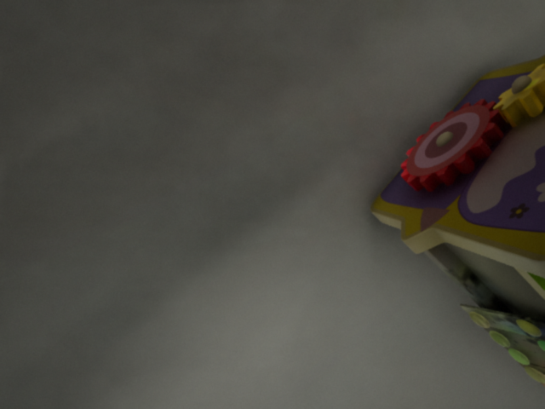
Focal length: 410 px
<question>How far is the surface at 245,106 away from the surface at 229,183? A rough figure will do.</question>
<answer>Measured point to point, the surface at 245,106 and the surface at 229,183 are 5 cm apart.</answer>
<question>How far away from the viewer does the surface at 391,373 sit? A rough figure will do.</question>
<answer>The depth at the surface at 391,373 is 28 cm.</answer>
<question>Tell me whether the surface at 411,235 is closer to the camera than the surface at 252,211. (yes/no)</question>
<answer>Yes.</answer>
<question>What distance separates the surface at 375,106 from the camera? A rough figure will do.</question>
<answer>The surface at 375,106 sits 25 cm from the camera.</answer>
<question>is the surface at 229,183 closer than 10 cm to the camera
(yes/no)</question>
<answer>No.</answer>
<question>What's the depth to the surface at 245,106? A rough figure will do.</question>
<answer>The depth of the surface at 245,106 is 23 cm.</answer>
<question>The surface at 315,233 is how far from the camera? A rough figure will do.</question>
<answer>In this image, the depth of the surface at 315,233 is roughly 25 cm.</answer>
